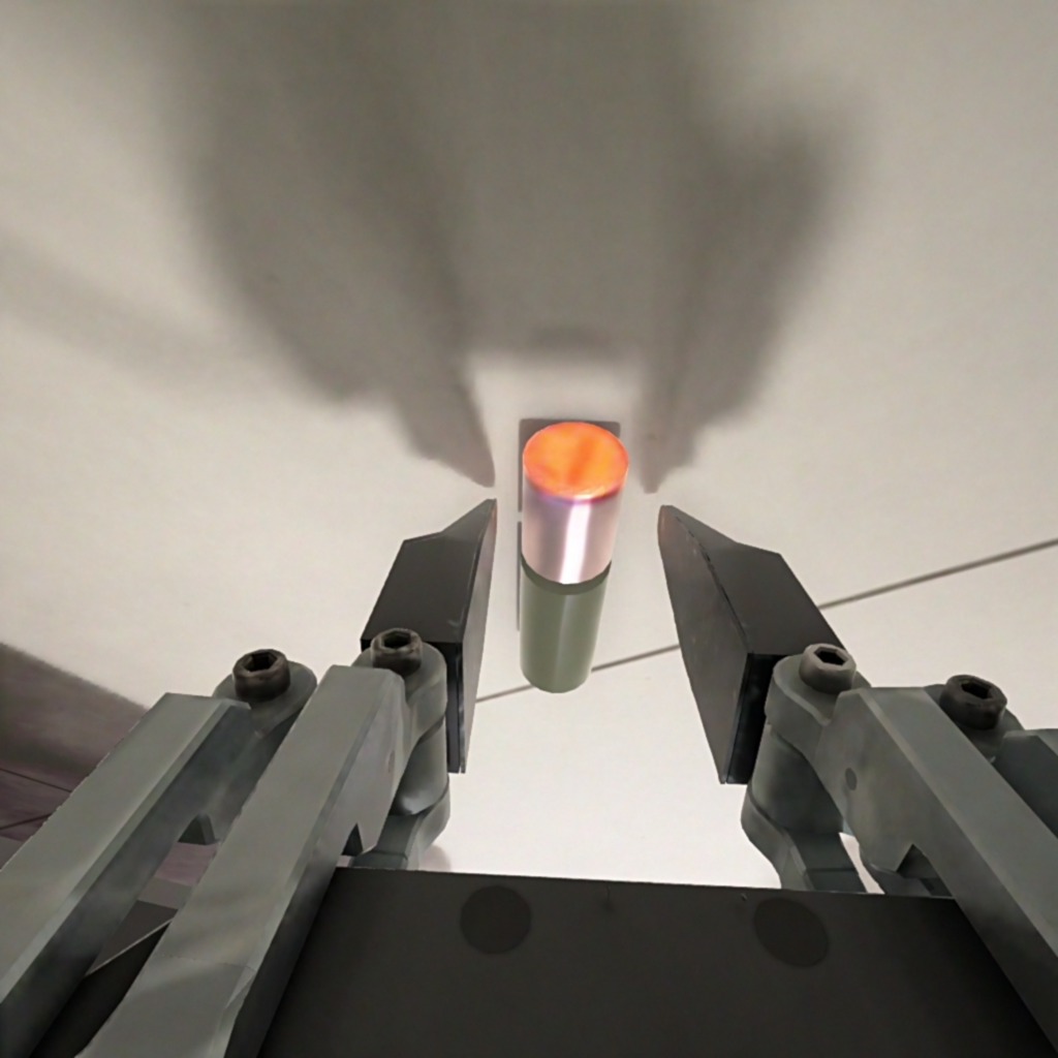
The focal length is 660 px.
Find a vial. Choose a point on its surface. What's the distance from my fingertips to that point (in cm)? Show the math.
Where the fingertips would meet: at (578, 514), depth ≈ 13.4 cm
Vial: at (576, 548), depth ≈ 12.7 cm
Forward = object depth - fingertip depth = 12.7 - 13.4 = -0.7 cm
Right of the fingertips ≈ -0.1 cm
Down from the fingertips ≈ 0.7 cm
Total distance = √(forward² + right² + down²) = √((-0.7)² + (-0.1)² + 0.7²) = 1.0 cm
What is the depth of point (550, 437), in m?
0.125
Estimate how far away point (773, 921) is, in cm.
4.5
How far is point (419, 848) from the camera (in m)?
0.073
